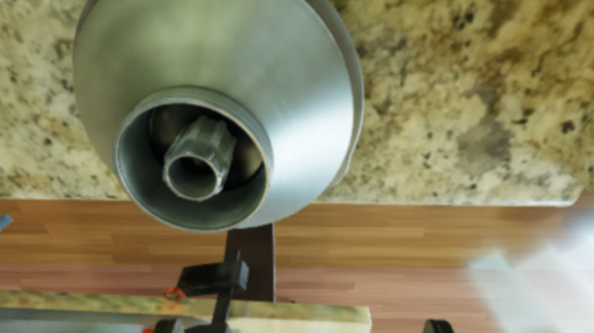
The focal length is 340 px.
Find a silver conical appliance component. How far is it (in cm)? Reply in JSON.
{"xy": [216, 119], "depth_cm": 13.7}
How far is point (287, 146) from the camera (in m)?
0.132
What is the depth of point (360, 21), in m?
0.169
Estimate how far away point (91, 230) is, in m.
1.440
